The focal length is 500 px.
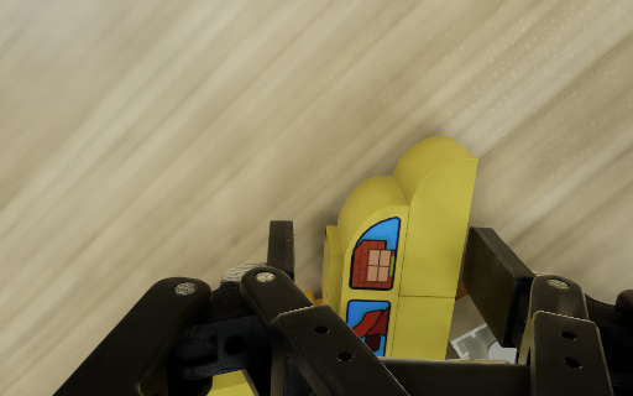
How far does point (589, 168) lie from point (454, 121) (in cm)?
5.6

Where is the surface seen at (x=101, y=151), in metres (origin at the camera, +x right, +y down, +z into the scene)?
(-0.077, -0.017, 0.181)

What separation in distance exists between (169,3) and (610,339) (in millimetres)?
159

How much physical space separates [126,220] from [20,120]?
0.050 m

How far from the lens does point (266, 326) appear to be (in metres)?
0.105

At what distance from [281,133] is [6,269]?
0.394ft

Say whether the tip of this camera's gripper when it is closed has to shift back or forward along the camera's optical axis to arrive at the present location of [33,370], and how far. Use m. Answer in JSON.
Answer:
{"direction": "forward", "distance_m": 0.039}

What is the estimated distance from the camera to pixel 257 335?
119 millimetres

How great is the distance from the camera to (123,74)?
0.565 feet

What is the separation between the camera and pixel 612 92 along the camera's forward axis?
0.587 feet

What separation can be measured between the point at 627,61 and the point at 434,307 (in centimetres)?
10.9

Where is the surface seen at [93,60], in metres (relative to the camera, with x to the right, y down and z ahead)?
(-0.075, -0.047, 0.170)

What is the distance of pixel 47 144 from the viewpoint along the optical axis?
180mm

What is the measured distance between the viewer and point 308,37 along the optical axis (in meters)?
0.170

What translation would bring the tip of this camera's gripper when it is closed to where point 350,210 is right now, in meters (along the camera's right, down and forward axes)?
(-0.010, -0.012, 0.004)

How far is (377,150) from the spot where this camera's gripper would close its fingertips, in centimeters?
3.5

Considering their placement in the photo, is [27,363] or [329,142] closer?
[329,142]

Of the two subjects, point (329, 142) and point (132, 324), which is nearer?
point (132, 324)

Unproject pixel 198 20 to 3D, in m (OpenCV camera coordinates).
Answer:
(-0.039, -0.059, 0.167)

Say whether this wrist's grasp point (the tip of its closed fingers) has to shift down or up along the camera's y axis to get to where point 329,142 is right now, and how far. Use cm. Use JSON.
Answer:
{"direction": "up", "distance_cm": 3.6}

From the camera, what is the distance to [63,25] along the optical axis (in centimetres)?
16.6

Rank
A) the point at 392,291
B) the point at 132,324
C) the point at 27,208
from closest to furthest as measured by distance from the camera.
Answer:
1. the point at 132,324
2. the point at 392,291
3. the point at 27,208

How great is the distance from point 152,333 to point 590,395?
0.078 m

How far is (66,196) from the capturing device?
186mm

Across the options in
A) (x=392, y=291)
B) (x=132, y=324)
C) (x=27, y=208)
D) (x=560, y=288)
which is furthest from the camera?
(x=27, y=208)

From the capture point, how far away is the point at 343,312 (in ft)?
0.554

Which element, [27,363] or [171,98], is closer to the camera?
[171,98]
